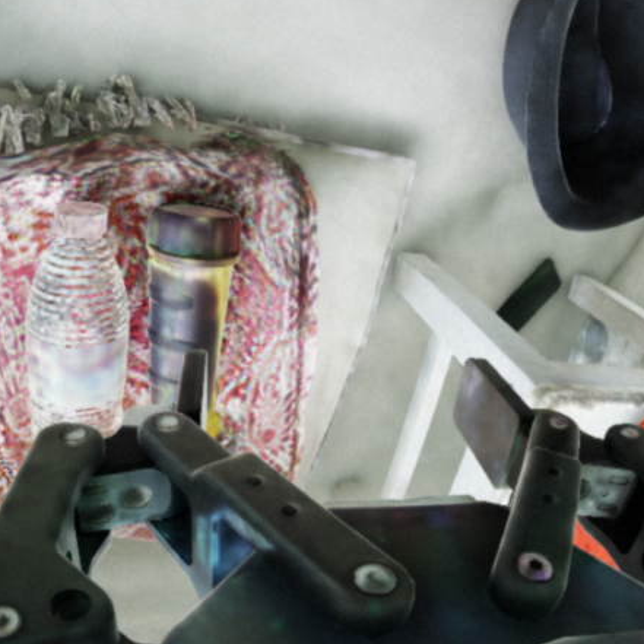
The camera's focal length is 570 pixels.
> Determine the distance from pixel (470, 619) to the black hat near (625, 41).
approximately 50.2cm
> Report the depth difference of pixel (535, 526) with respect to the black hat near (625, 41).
approximately -32.6cm
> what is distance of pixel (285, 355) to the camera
approximately 39.7cm
